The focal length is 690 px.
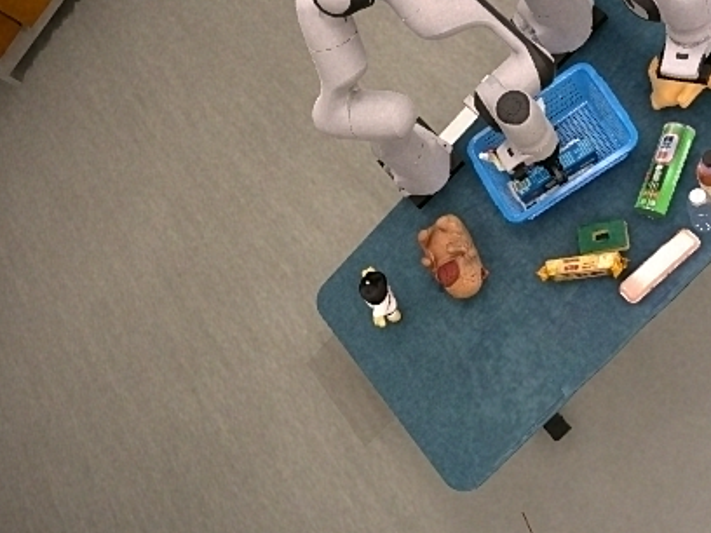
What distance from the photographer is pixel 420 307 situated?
178.2 centimetres

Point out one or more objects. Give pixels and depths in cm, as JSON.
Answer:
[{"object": "yellow biscuit pack", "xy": [574, 269], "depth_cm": 152.8}, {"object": "green chips can", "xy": [664, 183], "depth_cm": 146.6}, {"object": "blue basket", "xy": [492, 180], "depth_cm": 165.5}, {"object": "pink case", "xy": [633, 283], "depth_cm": 148.4}, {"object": "brown plush toy", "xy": [457, 279], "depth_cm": 163.2}]

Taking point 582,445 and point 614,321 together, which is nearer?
point 614,321

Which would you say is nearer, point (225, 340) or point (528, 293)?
point (528, 293)

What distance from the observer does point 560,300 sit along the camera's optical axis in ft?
5.209

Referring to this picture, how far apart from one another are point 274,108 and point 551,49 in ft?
5.947

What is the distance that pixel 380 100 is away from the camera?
150.5 centimetres

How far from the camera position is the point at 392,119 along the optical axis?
1491mm

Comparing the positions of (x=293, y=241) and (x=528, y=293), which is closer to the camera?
(x=528, y=293)

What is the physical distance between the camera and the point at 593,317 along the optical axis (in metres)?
1.535

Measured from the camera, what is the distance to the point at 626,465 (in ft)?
6.843

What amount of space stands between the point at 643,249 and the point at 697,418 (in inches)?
32.09

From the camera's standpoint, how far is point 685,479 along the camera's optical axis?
78.17 inches

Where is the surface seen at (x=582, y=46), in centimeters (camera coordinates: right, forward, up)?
(57.7, 172.7, 55.7)

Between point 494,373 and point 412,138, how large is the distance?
23.64 inches

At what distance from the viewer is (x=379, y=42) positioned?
3.073 meters

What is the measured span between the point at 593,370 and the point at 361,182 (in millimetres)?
1623

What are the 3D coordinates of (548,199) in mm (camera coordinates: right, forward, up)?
(444, 1556, 154)
